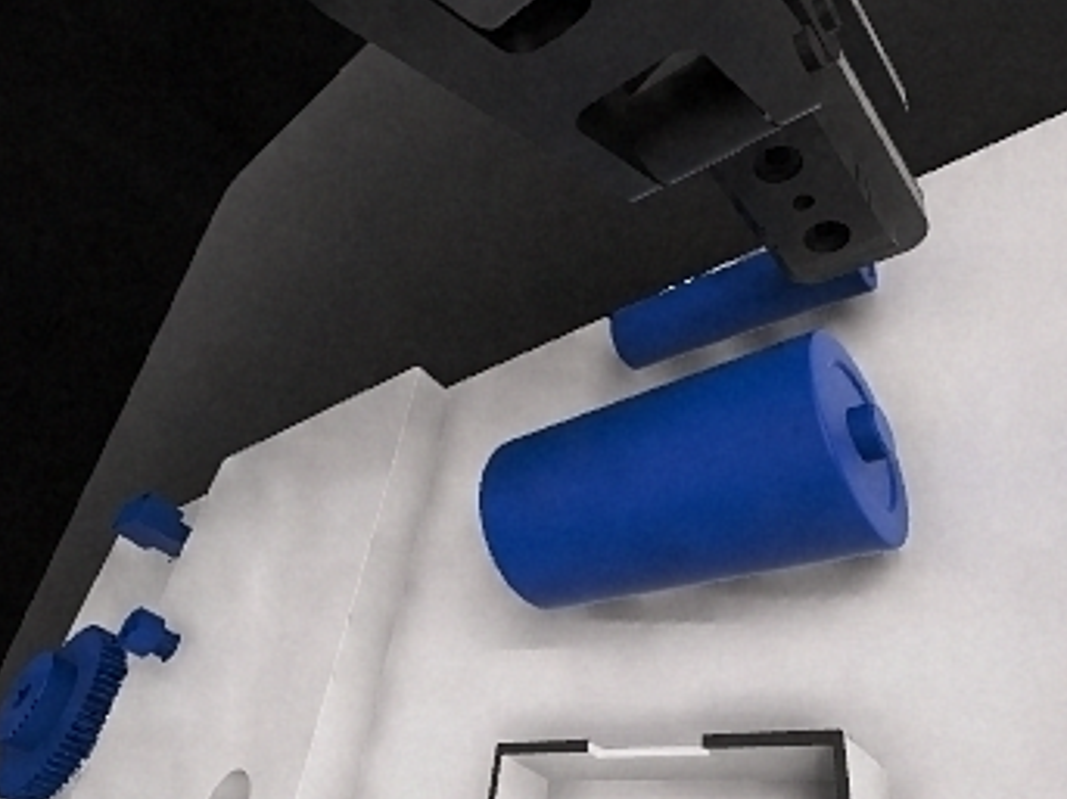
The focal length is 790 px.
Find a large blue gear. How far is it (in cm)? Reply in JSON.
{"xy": [38, 725], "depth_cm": 26.8}
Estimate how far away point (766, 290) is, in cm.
14.9
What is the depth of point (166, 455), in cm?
41.7
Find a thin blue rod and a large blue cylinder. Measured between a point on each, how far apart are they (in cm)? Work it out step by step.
Thin blue rod: pixel (751, 306), depth ~ 15.2 cm
Large blue cylinder: pixel (595, 517), depth ~ 12.2 cm
Difference in the image plane ~ 5.2 cm
Depth difference = 15.2 - 12.2 = 3.0 cm
Distance = sqrt(difference in the image plane**2 + depth difference**2) = sqrt(5.2**2 + 3.0**2) = 6.0 cm
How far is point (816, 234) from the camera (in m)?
0.12
